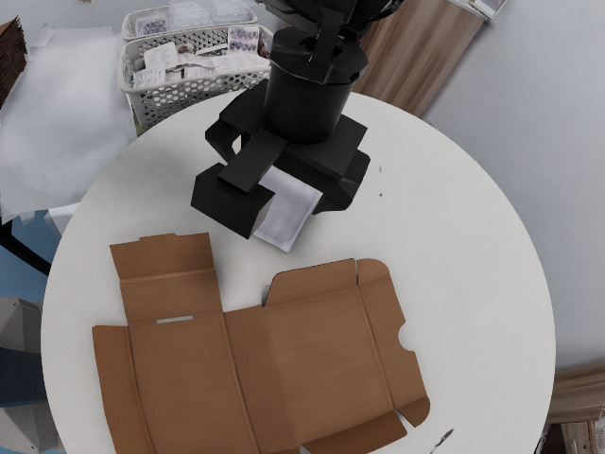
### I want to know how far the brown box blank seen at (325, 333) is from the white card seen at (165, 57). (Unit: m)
0.526 m

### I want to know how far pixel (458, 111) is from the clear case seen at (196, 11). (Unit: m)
1.216 m

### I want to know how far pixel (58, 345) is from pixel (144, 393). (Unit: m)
0.109 m

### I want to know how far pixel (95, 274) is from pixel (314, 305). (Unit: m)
0.233 m

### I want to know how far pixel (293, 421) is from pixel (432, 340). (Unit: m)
0.189 m

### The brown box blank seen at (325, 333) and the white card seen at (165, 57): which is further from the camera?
the white card

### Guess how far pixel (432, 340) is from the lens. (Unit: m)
0.289 m

